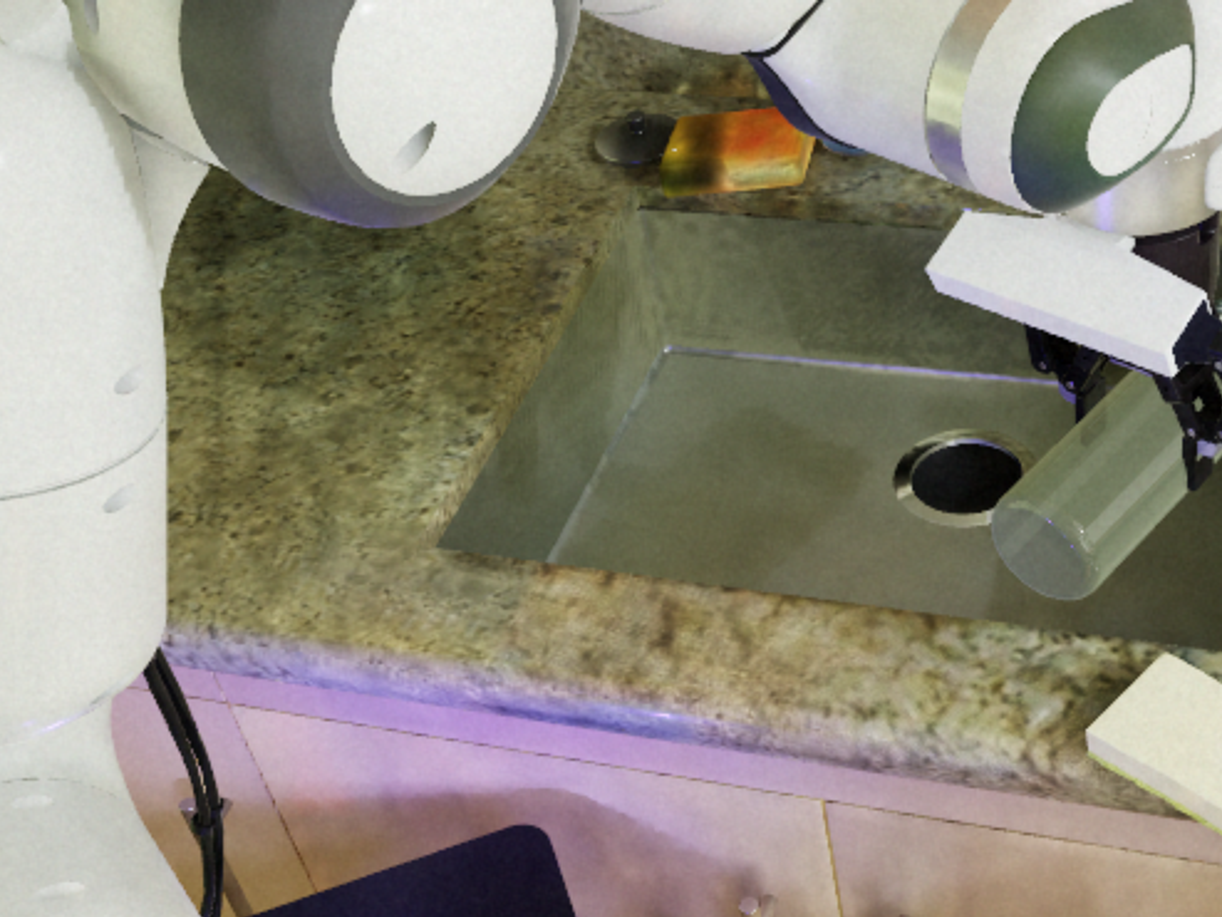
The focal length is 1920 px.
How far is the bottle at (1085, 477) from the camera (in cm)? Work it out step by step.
Actual size: about 6.7 cm
Edges: (1054, 446), (1143, 537)
Size in the image = sqrt((1143 - 1054)^2 + (537 - 446)^2) = 127 px
Depth = focal length * actual size / size in the image = 1920 * 6.7 / 127 = 101.3 cm
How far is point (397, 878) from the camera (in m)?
1.133
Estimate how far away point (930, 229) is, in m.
1.379
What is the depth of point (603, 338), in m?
1.414
